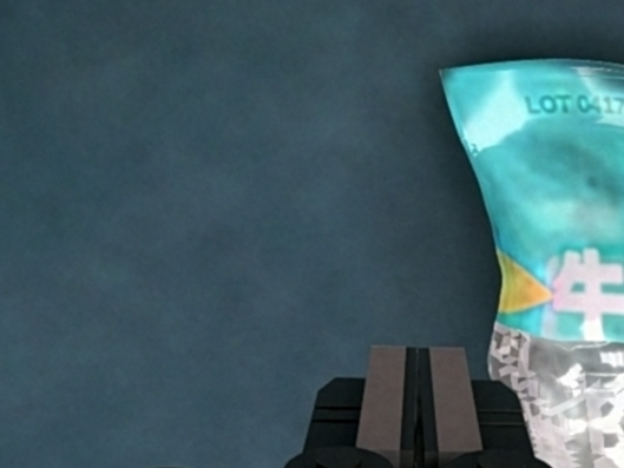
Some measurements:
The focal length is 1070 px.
Query: How far is the spot at (x=346, y=93) from me, looking through this camera (metres)? Number only.
Result: 0.285
Query: Would you say the spot at (x=409, y=350) lies more than 0.27 m from where the camera is?
Result: Nope
Query: Distance of the spot at (x=589, y=130) from the lens (metres)? Number only.
Result: 0.271
Query: What's the distance to the spot at (x=237, y=459) from the camera position (metres)? Number only.
Result: 0.315
Query: Would you say the spot at (x=93, y=377) lies more than 0.2 m from where the camera is?
Result: Yep
